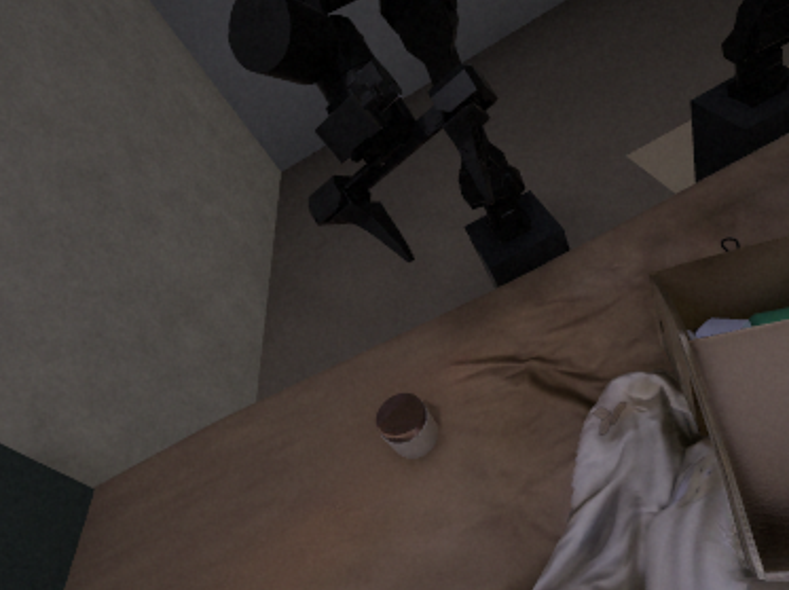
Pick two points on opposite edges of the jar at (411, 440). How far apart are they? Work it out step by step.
True span ~ 6.3 cm
Endpoints: (397, 452), (435, 420)
Span in pixels = sqrt((435 - 397)**2 + (452 - 420)**2) = 50 px
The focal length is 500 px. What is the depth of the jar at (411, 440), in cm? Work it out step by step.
Depth = focal length * true span / span in pixels = 500 * 6.3 / 50 = 63.0 cm
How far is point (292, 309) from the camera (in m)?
1.821
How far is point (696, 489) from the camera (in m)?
0.412
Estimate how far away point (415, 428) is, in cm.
62.0
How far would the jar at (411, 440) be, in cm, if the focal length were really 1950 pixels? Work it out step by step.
Depth = focal length * true span / span in pixels = 1950 * 6.3 / 50 = 245.7 cm
